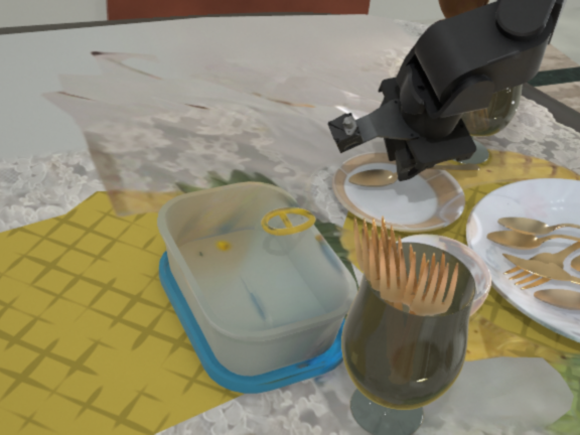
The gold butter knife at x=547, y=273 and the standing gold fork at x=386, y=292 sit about 307 mm from each other.
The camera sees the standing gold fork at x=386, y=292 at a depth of 514 mm.
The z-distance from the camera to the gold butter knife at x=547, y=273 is 759 mm.
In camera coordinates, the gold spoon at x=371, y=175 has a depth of 877 mm.
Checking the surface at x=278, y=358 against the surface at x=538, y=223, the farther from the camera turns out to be the surface at x=538, y=223.
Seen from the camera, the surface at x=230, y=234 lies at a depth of 761 mm.
